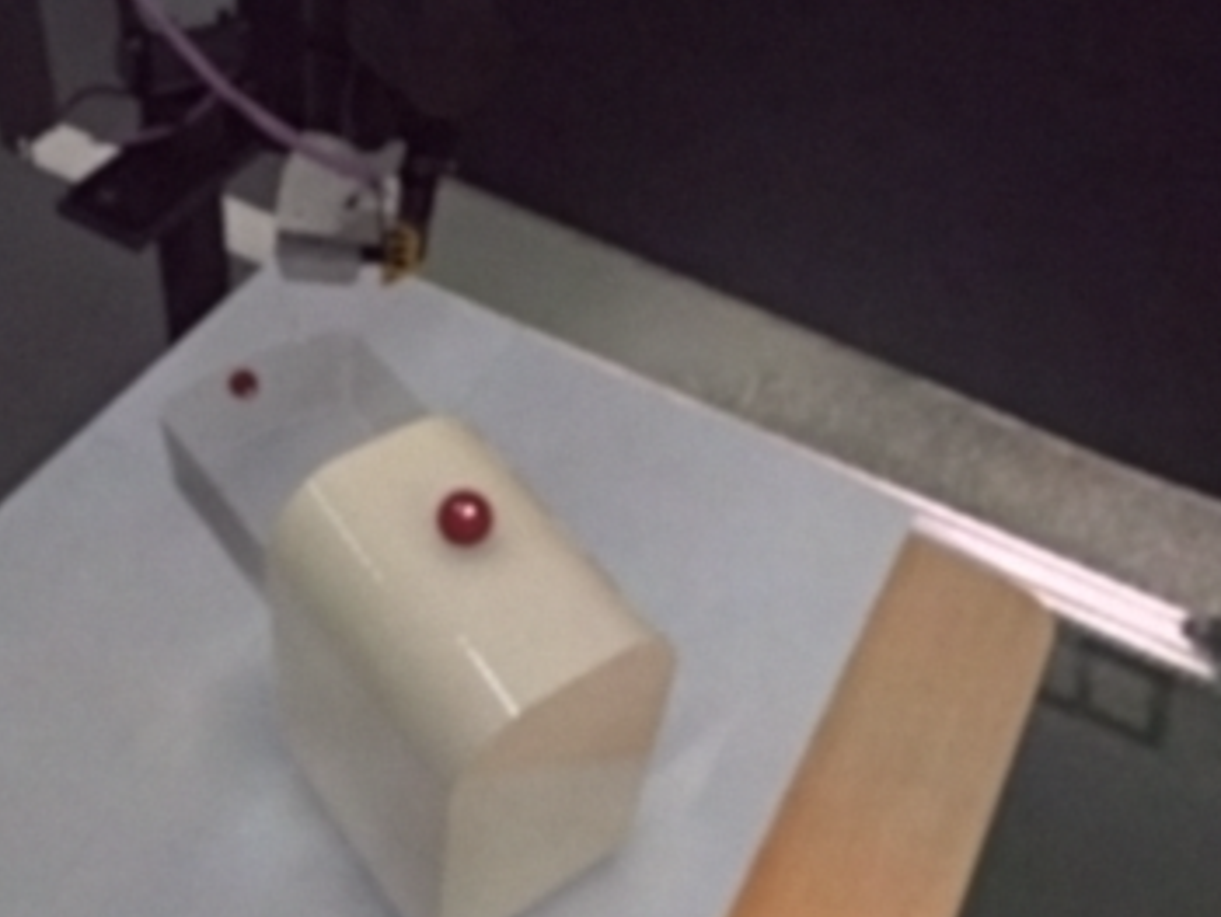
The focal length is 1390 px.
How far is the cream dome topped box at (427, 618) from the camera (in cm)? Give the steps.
Real span ≈ 32.1 cm
Endpoints: (251, 353), (592, 864)
Span in pixels = sqrt((592 - 251)^2 + (864 - 353)^2) = 614 px
Depth = focal length * real span / span in pixels = 1390 * 32.1 / 614 = 72.7 cm
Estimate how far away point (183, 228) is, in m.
1.131
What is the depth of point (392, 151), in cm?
70.5
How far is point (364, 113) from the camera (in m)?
0.701
